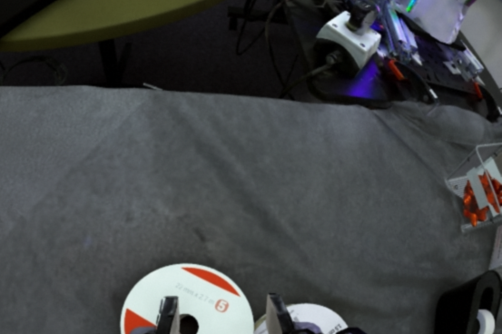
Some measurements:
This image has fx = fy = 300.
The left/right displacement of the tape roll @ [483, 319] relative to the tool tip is 266 millimeters to the right.
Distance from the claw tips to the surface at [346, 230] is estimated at 186 millimeters.
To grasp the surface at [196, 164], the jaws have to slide left.
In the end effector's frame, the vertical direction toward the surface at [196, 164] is up.
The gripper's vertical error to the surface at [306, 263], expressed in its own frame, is 22 millimeters down.
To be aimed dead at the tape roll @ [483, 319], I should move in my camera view down.
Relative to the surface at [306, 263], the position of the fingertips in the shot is lower.
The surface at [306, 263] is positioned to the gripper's right.
